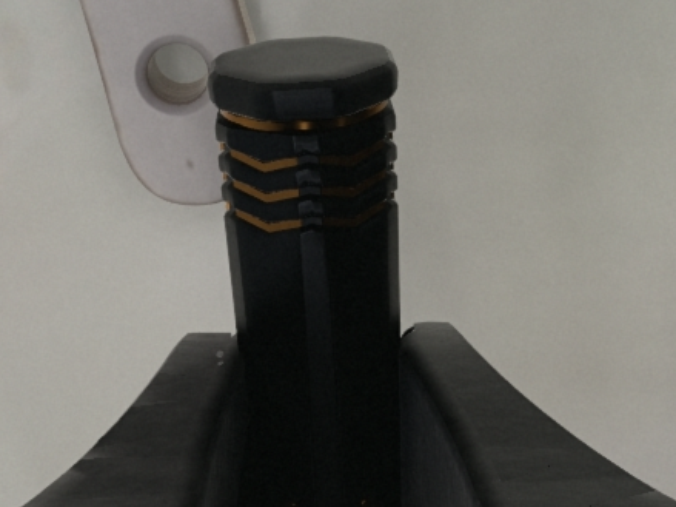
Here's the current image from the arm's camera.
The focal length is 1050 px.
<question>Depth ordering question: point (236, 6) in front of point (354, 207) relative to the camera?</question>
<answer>no</answer>
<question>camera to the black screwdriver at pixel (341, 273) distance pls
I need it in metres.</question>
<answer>approximately 0.105 metres</answer>
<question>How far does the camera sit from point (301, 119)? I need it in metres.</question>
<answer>approximately 0.098 metres</answer>
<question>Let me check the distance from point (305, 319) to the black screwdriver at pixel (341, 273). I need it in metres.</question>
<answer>approximately 0.006 metres</answer>
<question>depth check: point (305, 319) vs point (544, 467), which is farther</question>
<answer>point (305, 319)</answer>
